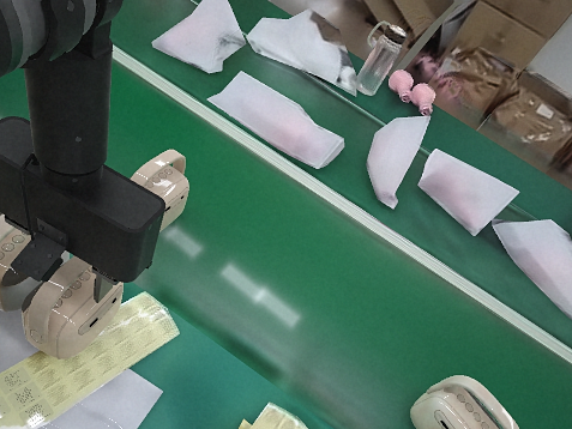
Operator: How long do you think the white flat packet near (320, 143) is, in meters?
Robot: 0.30 m.
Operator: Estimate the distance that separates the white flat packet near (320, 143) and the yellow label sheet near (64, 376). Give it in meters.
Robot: 0.64 m.
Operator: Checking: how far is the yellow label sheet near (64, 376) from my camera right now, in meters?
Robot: 0.45 m.
